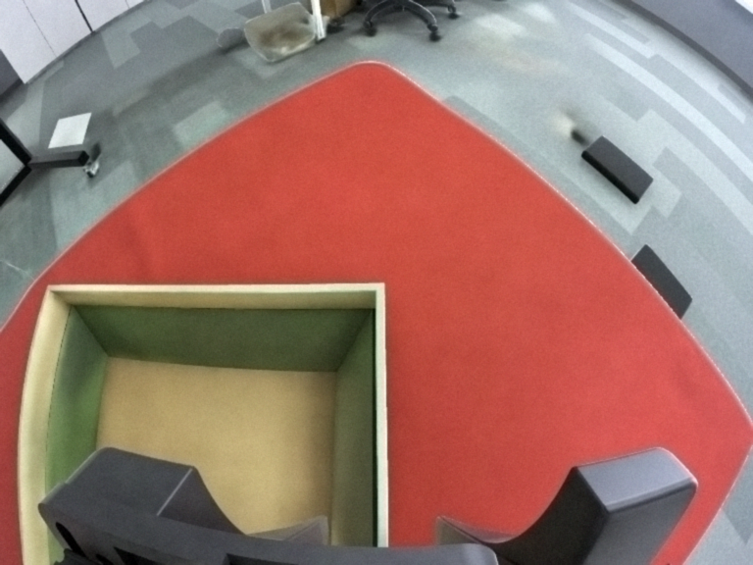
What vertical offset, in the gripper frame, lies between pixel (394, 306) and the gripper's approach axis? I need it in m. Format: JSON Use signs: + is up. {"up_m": 0.051}
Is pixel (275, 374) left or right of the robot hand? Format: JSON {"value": "left"}
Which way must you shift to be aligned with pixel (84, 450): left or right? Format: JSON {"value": "left"}
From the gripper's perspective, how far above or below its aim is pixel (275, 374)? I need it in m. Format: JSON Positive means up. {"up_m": 0.012}
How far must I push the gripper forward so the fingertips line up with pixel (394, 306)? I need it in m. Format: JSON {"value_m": 0.150}
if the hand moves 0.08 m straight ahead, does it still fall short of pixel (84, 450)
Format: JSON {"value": false}
